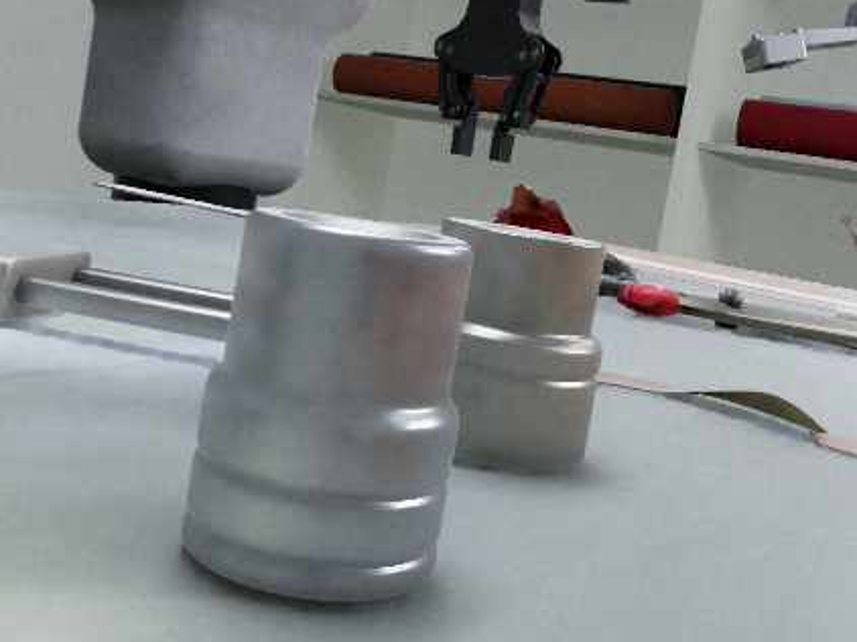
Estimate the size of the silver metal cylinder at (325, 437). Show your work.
Physical span ~ 5.2 cm
Endpoints: (299, 596), (362, 219)
Span in the image = sqrt((362 - 299)**2 + (596 - 219)**2) = 382 px
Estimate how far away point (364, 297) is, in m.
0.134
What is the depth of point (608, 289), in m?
0.557
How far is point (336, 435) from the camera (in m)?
0.133
